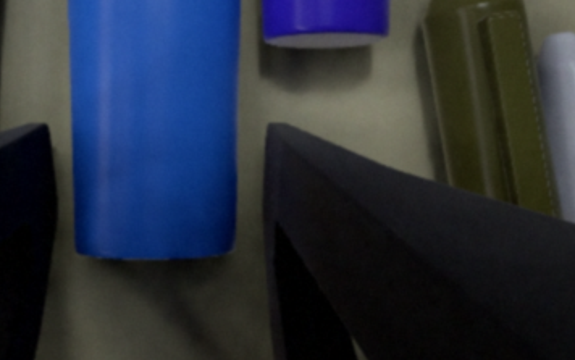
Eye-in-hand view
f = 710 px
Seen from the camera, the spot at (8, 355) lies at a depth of 7 centimetres.
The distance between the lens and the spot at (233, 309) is 10 centimetres.
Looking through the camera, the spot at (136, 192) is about 9 centimetres away.
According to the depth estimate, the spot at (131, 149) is 8 centimetres from the camera.
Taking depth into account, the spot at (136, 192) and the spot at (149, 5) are 2 centimetres apart.
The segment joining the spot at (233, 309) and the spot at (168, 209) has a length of 2 centimetres.
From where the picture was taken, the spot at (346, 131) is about 10 centimetres away.
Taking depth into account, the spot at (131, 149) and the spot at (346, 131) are 3 centimetres apart.
